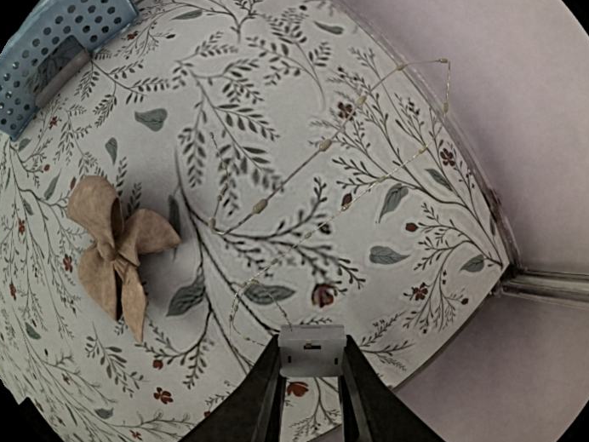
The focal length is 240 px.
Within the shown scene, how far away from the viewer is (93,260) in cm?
12.1

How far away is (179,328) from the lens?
136mm

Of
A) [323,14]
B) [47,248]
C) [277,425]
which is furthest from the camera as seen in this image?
[323,14]

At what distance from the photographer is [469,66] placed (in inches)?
5.04

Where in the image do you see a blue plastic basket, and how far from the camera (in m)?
(128, 12), 0.128 m

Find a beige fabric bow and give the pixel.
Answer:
[87,203]

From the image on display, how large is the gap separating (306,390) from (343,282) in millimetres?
85

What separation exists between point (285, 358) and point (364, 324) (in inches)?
3.32

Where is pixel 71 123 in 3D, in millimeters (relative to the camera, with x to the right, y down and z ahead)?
(-203, -86, 134)

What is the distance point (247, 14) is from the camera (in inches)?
6.10

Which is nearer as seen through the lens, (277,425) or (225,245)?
(277,425)

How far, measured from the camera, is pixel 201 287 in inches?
5.50

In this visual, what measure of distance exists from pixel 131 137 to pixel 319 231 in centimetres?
15.3

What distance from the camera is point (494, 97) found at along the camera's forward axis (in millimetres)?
126

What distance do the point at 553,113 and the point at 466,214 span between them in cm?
11.4

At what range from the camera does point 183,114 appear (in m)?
0.145

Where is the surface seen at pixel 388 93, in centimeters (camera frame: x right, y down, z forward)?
(7.4, -10.2, 16.1)

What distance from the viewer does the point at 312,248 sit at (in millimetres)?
148

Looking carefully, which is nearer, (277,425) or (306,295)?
(277,425)
